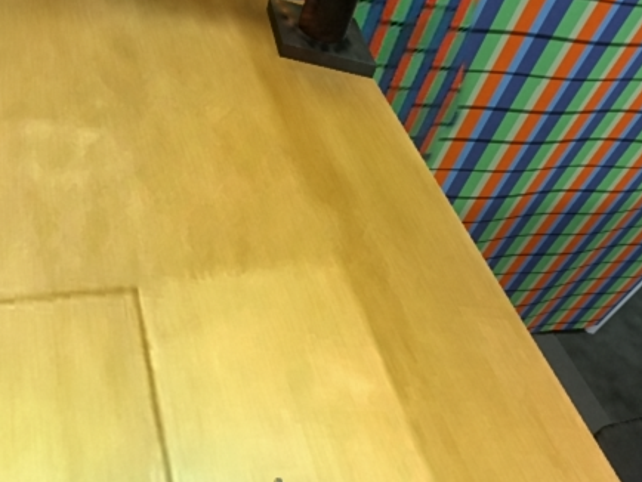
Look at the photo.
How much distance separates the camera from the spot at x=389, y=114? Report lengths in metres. 0.330
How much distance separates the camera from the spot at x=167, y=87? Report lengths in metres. 0.292
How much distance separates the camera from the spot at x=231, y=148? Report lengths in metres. 0.275
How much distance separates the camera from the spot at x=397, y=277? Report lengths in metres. 0.250
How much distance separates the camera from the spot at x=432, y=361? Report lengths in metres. 0.226
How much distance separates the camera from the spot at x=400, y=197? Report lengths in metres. 0.285
